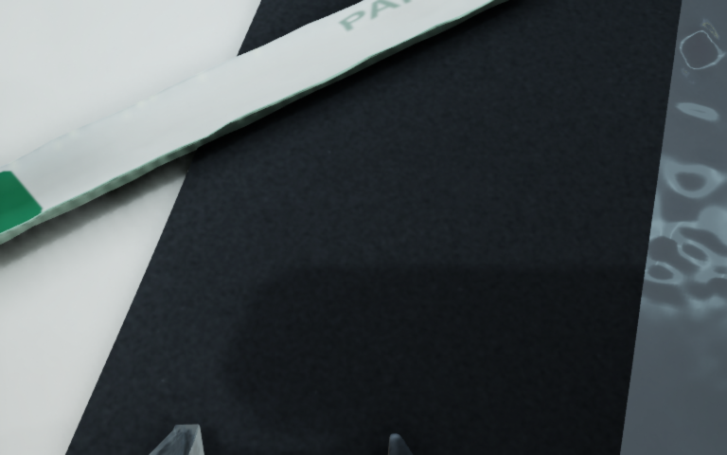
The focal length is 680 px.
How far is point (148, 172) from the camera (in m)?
0.126
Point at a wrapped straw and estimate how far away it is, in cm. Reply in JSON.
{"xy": [221, 101], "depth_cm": 12.2}
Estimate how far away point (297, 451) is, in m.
0.110
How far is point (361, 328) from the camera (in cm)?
11.7
